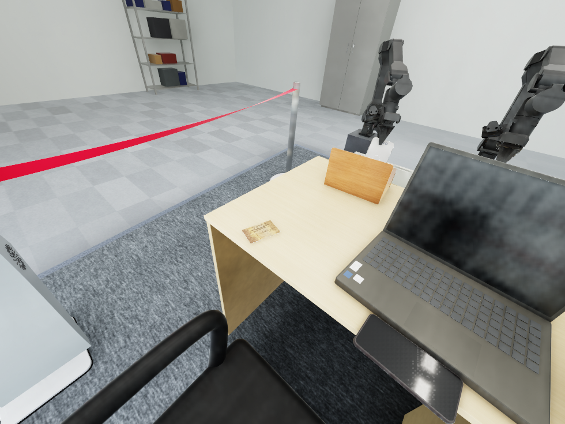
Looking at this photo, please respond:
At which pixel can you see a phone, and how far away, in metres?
(381, 345), 0.374 metres

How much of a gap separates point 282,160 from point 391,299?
7.417 ft

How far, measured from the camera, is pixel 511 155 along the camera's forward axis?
67.7 centimetres

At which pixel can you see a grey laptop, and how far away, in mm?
(482, 295), 457 mm

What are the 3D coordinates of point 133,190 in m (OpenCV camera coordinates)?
(-1.283, -0.181, 1.904)

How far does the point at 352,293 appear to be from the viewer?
44.3 centimetres

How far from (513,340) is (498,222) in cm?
20.5

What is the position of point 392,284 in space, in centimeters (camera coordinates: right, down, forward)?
(22.3, 14.7, 46.1)

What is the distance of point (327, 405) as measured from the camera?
2.867ft

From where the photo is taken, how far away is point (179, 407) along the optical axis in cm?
47.8

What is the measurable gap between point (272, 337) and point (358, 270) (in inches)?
30.13

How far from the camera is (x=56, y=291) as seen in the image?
45.08 inches

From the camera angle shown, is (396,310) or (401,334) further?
(396,310)

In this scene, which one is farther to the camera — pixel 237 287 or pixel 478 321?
pixel 237 287

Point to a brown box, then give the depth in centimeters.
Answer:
(368,177), 68.7 centimeters

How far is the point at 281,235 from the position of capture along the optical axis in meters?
0.574

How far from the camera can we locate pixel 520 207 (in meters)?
0.415

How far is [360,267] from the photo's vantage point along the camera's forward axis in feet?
1.599

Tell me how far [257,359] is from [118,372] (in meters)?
0.745

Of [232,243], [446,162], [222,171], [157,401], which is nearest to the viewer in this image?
[446,162]

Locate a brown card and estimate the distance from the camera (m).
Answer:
(258,232), 0.572 m
